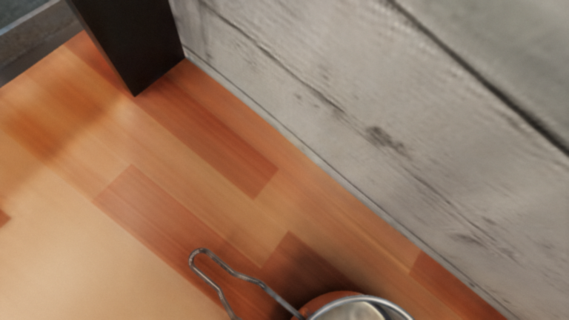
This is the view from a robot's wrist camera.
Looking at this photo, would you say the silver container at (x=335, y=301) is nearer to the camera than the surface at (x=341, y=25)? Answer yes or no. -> No
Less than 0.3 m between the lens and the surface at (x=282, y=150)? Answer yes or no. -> Yes
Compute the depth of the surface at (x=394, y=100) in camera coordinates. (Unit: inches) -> About 3.4 in
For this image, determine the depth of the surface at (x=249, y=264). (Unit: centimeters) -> About 15.3 cm
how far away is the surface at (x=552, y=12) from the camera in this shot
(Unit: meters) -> About 0.047 m
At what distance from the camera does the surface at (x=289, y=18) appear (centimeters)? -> About 9.0 cm
